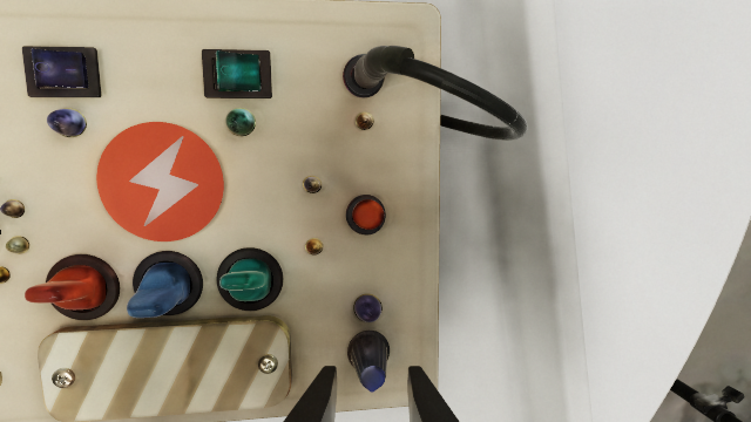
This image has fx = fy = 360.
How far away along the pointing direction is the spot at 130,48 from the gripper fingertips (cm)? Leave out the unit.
3.3
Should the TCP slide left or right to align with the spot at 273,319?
left
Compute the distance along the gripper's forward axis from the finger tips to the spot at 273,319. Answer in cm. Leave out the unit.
1.4
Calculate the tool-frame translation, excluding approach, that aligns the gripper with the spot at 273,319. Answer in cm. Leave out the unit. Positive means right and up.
[-3.5, 1.3]
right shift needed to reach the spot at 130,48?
No
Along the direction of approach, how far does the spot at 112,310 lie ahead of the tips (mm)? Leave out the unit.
12
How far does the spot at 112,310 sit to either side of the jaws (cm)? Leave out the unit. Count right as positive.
-9.1
